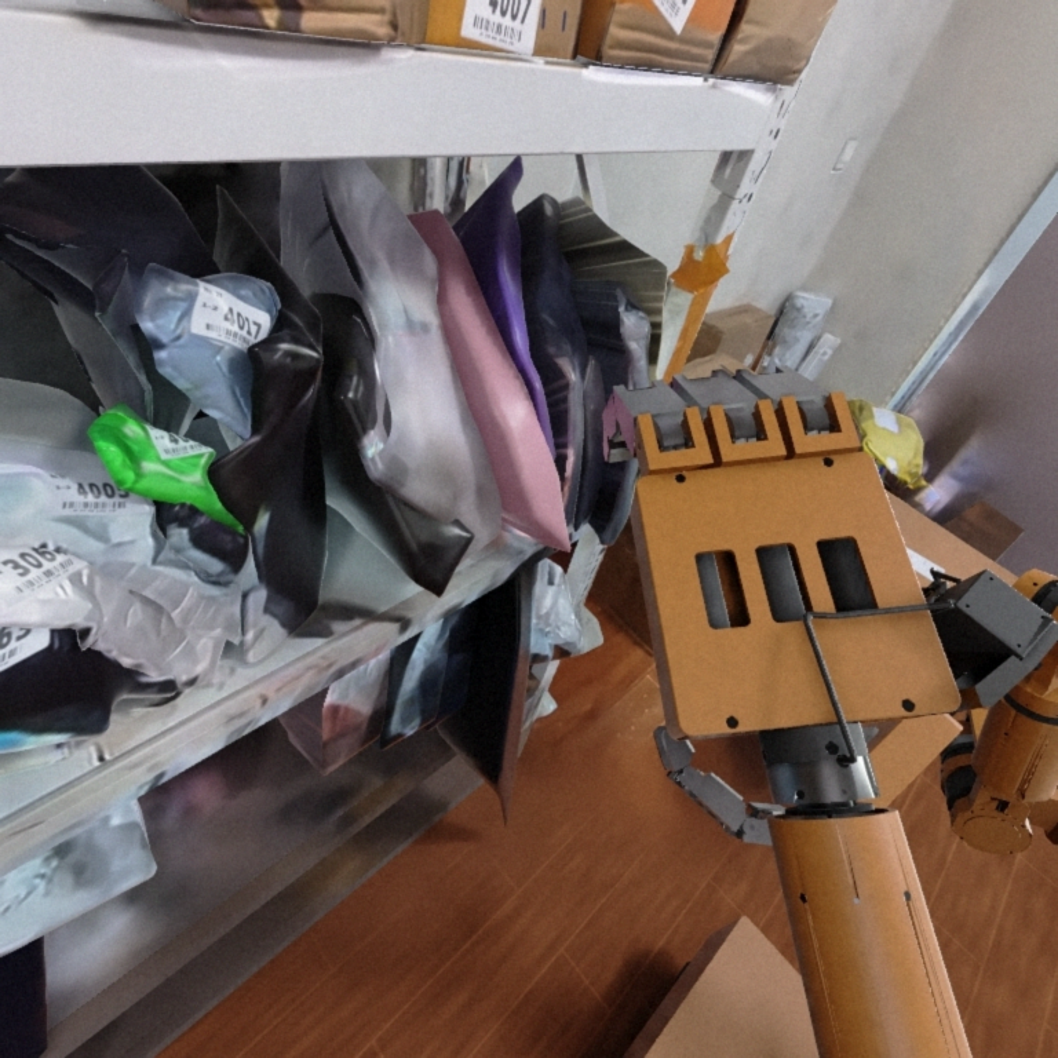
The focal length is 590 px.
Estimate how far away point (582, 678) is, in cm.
186.1
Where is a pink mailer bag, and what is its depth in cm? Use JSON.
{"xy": [482, 361], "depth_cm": 64.9}
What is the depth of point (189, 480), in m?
0.445
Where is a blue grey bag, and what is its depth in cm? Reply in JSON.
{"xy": [225, 313], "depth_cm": 42.9}
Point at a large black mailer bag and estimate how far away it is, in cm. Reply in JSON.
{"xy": [289, 482], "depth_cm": 55.1}
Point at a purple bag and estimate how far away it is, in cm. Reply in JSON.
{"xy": [499, 233], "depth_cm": 67.9}
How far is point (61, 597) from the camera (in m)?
0.415
